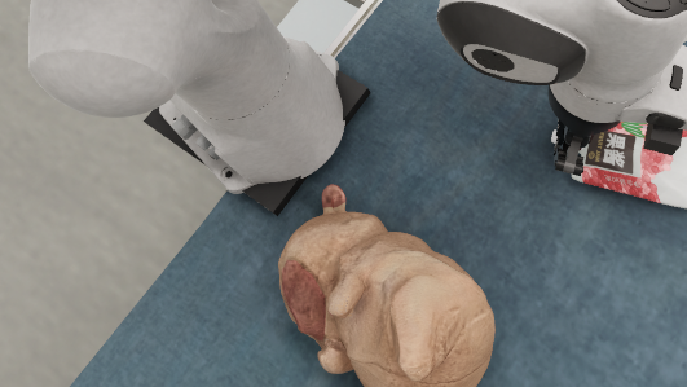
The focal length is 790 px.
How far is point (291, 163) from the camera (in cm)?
83.3
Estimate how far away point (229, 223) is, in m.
0.860
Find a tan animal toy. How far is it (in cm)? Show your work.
Position in the image: (373, 329)
Endpoints: (284, 248), (482, 375)
Size in the image = √((482 - 284)² + (375 - 248)²) = 235 px
Physical size ≈ 21.7 cm
Distance = focal length · physical size / size in the image = 790 · 21.7 / 235 = 72.9 cm
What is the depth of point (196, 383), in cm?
79.5
